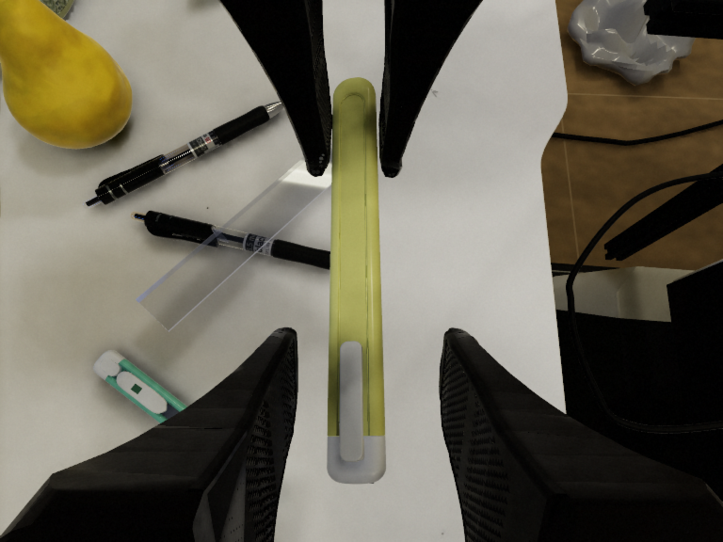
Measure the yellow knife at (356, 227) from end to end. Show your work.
True span ~ 12.3 cm
Endpoints: (356, 77), (356, 484)
Span in pixels = 484 - 77 = 407 px
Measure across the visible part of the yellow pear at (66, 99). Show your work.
True span ~ 7.2 cm
Endpoints: (66, 21), (66, 148)
Span in pixels = 148 - 21 = 127 px
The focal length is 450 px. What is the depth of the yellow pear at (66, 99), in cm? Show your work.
Depth = focal length * true span / span in pixels = 450 * 7.2 / 127 = 25.5 cm
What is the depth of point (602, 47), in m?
1.190
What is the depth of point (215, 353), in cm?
27.0
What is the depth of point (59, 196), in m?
0.300
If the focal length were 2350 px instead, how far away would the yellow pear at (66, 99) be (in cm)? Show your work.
Depth = focal length * true span / span in pixels = 2350 * 7.2 / 127 = 133.2 cm
